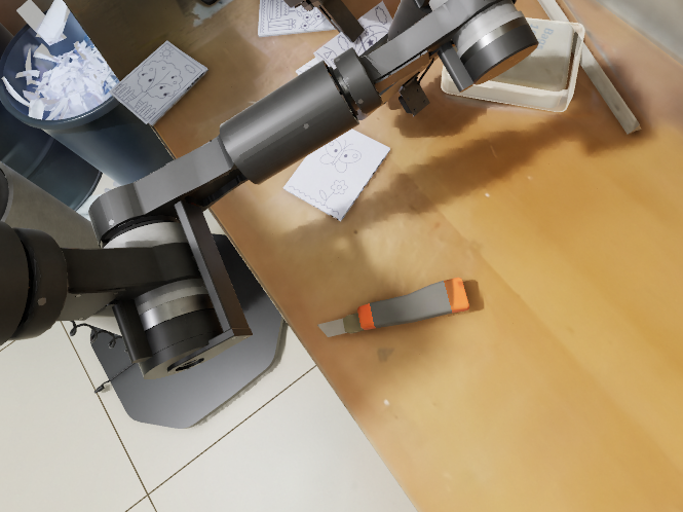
What's the z-distance of the surface at column 354, row 149 from the camera?
1) 28.6 centimeters
2) 68.6 centimeters
3) 44.3 centimeters

2) 68.6 centimeters

Find the depth of the white card near column 321, row 183.
1) 67.6 centimeters
2) 30.9 centimeters
3) 14.1 centimeters

1) 67.6 centimeters

How far is the surface at column 87, row 184 from where the picture was taken?
1) 323.8 centimeters
2) 169.8 centimeters

2) 169.8 centimeters

Depth comparison between the surface at column 306, row 80 and the surface at column 505, row 80: which is farther?
1) the surface at column 306, row 80
2) the surface at column 505, row 80

2) the surface at column 505, row 80

Depth of the surface at column 54, row 21 from the viewer?
1) 204.7 centimeters
2) 49.1 centimeters
3) 127.2 centimeters
4) 79.0 centimeters

3) 127.2 centimeters

Tell me how far into the scene the surface at column 29, row 59 sits, measured from the camera.
1) 75.2 centimeters
2) 134.3 centimeters
3) 42.1 centimeters

2) 134.3 centimeters

What is the distance between the camera and the surface at column 301, row 1?
1) 135.4 centimeters
2) 64.9 centimeters
3) 590.0 centimeters
4) 282.6 centimeters

2) 64.9 centimeters

Find the real distance, not the image one, between the surface at column 87, row 184 and the surface at column 54, row 21.
1) 36.1 centimeters
2) 23.1 centimeters
3) 56.3 centimeters

3) 56.3 centimeters

